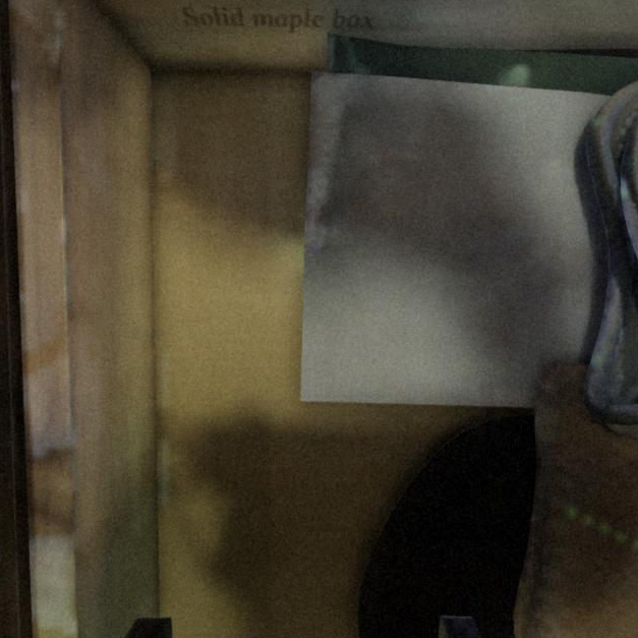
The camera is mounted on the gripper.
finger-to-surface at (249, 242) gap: 174 mm.
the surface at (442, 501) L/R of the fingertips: Right.
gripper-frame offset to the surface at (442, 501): Right: 63 mm, down: 35 mm, forward: 101 mm.
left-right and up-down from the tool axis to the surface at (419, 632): Right: 51 mm, down: 106 mm.
